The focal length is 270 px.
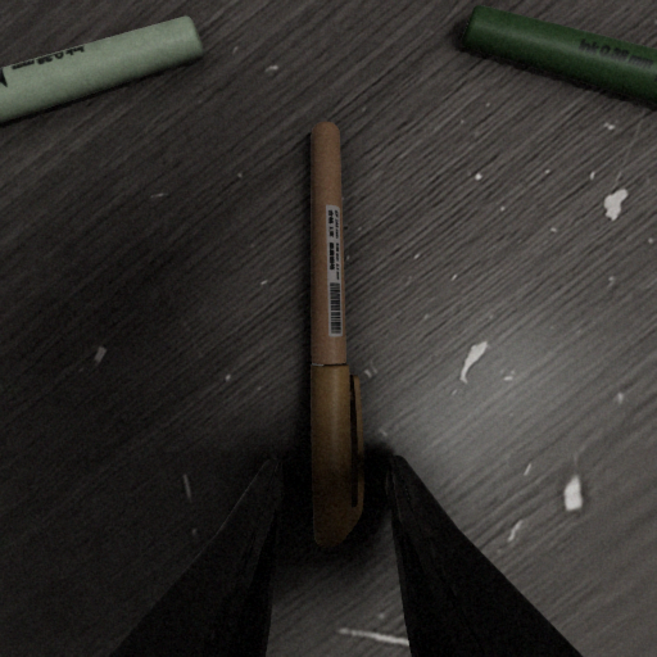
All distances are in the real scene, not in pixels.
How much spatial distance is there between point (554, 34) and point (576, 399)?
0.122 metres

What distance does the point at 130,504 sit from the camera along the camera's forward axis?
0.328ft

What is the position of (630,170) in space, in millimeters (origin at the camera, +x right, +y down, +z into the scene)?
(108, -57, 99)

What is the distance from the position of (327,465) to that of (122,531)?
8.2cm

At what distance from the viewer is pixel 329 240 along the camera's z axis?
0.088 m

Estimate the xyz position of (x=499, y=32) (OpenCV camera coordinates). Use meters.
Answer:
(0.056, -0.097, 0.090)

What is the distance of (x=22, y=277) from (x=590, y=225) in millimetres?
207

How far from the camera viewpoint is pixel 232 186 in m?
0.100

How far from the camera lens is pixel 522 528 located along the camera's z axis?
99 millimetres

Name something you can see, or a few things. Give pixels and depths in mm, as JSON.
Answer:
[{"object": "brown pen cap", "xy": [327, 462], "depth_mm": 86}, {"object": "pale green pen", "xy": [63, 85], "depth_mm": 92}]

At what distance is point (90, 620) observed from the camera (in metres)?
0.100

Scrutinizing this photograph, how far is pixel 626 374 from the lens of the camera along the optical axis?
0.324 feet

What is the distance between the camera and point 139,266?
100 millimetres

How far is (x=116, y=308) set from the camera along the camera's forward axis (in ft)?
0.328

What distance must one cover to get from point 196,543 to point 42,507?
5.8cm
